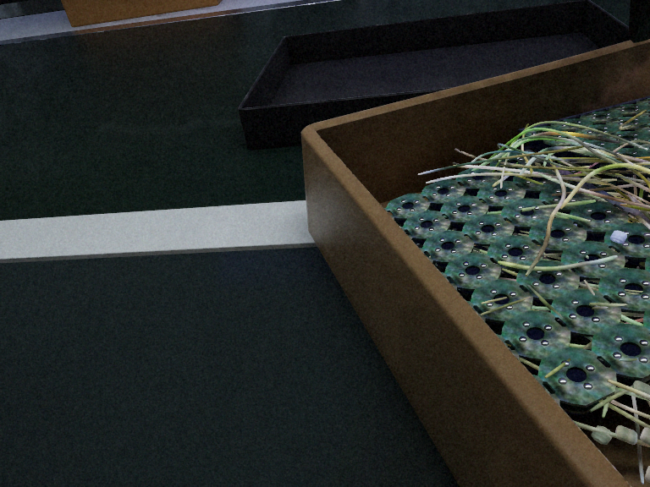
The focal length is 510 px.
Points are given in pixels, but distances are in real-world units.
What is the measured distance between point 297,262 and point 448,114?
0.351ft

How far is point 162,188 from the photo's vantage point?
0.341m

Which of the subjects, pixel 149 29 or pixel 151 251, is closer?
pixel 151 251

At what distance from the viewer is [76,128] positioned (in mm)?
464

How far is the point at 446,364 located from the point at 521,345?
0.034m

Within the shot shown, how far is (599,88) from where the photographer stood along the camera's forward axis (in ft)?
0.922

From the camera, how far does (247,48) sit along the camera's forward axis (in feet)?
2.005

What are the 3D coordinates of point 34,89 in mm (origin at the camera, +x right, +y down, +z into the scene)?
(-338, -179, 598)

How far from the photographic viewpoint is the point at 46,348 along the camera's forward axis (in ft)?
0.751

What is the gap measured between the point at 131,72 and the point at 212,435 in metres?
0.529

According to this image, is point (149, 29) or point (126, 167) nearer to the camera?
point (126, 167)

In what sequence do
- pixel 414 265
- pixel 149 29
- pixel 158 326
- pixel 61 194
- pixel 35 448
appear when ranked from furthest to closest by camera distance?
pixel 149 29
pixel 61 194
pixel 158 326
pixel 35 448
pixel 414 265

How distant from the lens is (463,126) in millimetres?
267

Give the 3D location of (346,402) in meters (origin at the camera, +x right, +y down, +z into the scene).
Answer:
(0.008, 0.057, 0.183)

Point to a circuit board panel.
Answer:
[474,270]

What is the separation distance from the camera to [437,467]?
0.159 m

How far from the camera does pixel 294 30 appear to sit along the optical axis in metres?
0.654

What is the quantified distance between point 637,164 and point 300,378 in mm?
144
